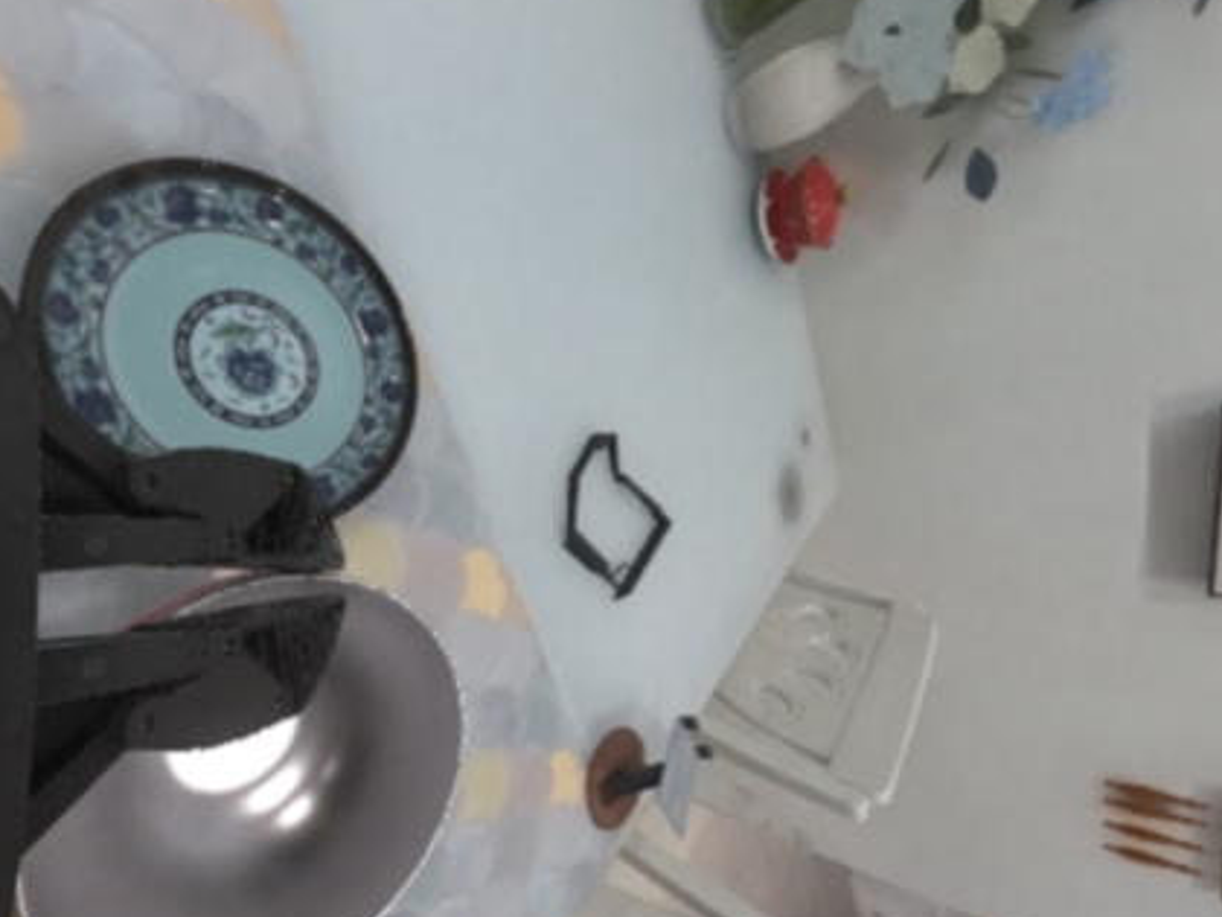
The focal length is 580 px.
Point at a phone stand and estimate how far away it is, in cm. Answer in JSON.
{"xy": [615, 767], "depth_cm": 54.4}
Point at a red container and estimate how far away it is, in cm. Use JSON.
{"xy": [816, 187], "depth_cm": 69.2}
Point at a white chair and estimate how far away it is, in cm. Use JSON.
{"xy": [897, 656], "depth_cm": 79.3}
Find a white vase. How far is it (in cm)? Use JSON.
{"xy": [801, 109], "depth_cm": 66.7}
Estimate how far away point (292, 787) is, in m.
0.221
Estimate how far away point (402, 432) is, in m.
0.348
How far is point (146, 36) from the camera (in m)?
0.280
